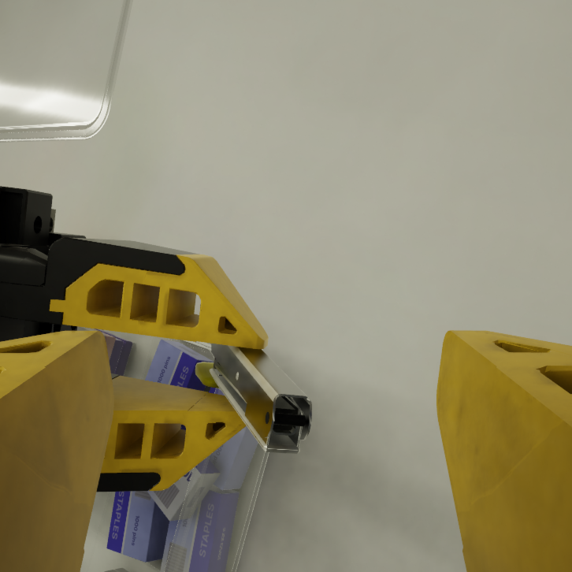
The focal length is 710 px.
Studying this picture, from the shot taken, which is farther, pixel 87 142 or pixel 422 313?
pixel 87 142

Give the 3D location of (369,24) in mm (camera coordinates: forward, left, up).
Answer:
(351, -41, 129)

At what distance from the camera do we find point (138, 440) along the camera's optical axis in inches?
9.34

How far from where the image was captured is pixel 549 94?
29.4 cm

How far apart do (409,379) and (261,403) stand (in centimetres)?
13.0

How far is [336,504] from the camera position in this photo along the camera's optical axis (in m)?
0.315

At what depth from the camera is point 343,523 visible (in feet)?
1.020

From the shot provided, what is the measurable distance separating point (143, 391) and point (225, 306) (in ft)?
0.157

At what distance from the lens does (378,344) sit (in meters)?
0.317

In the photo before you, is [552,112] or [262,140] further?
[262,140]

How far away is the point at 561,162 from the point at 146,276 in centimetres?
17.5

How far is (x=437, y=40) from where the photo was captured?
0.328 metres

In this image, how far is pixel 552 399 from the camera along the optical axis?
0.218ft

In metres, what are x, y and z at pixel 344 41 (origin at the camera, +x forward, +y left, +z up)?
(0.357, -0.029, 0.122)

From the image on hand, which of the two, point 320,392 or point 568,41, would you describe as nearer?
point 568,41

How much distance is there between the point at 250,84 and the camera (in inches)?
15.24

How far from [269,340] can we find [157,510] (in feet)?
0.329
